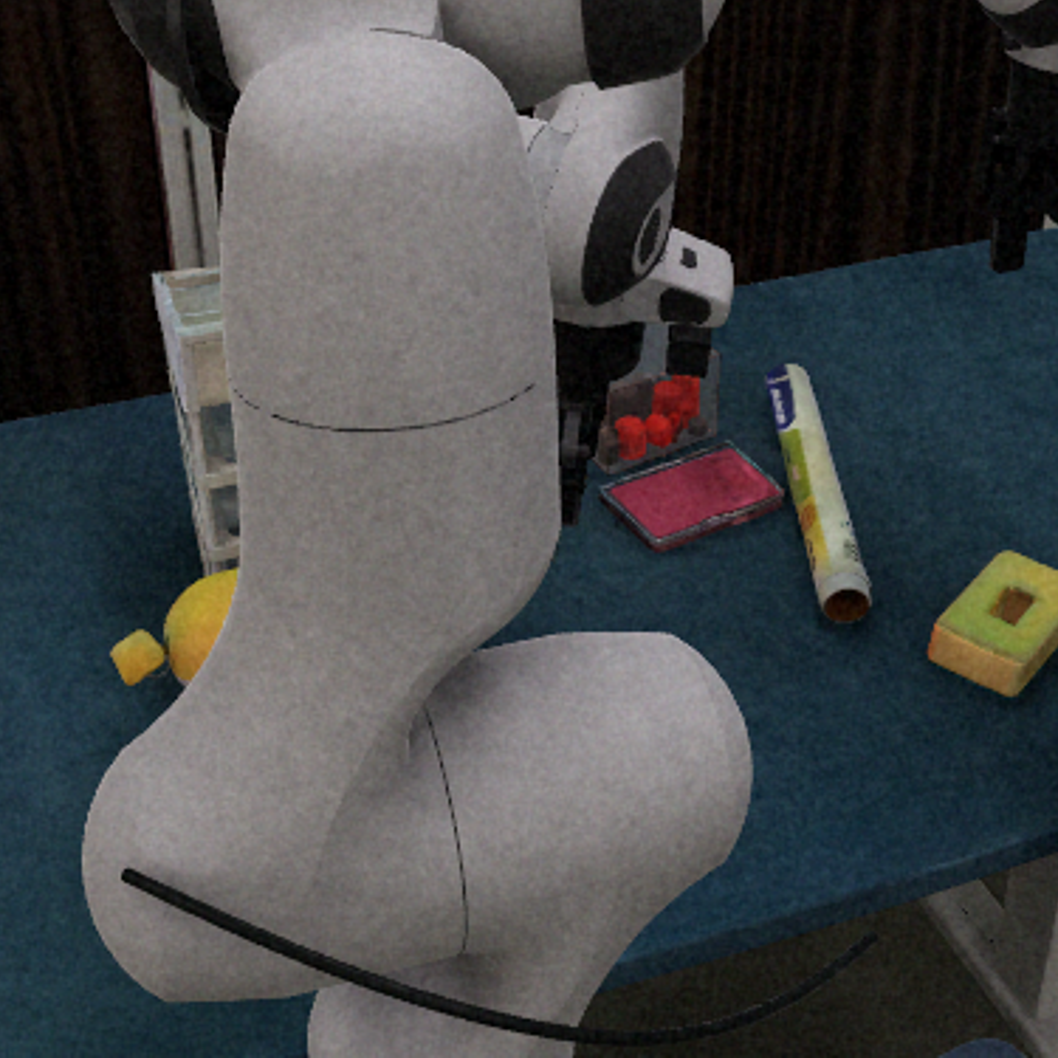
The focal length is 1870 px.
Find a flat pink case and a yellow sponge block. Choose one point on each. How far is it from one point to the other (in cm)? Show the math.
Flat pink case: at (726, 475), depth ≈ 148.2 cm
Yellow sponge block: at (1017, 644), depth ≈ 127.8 cm
Difference across the image ≈ 21.1 cm
Depth difference = 148.2 − 127.8 = 20.4 cm
Total distance = √(difference across the image² + depth difference²) = √(21.1² + 20.4²) = 29.3 cm
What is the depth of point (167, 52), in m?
0.622
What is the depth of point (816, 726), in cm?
125.6
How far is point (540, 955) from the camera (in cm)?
70.4
